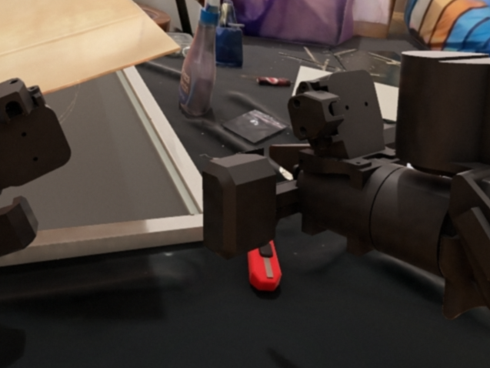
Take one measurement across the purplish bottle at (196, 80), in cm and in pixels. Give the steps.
Actual size ≈ 14.2 cm
Edge pixels: (191, 115), (206, 26)
Apparent size = √((206 − 191)² + (115 − 26)²) = 90 px
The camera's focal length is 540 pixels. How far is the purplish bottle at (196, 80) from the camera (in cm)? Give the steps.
Depth = focal length × actual size / apparent size = 540 × 14.2 / 90 = 85.2 cm
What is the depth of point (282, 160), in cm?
46.9
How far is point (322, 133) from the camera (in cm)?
33.8
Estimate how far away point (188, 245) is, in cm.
58.2
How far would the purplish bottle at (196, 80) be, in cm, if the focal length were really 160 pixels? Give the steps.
Depth = focal length × actual size / apparent size = 160 × 14.2 / 90 = 25.2 cm
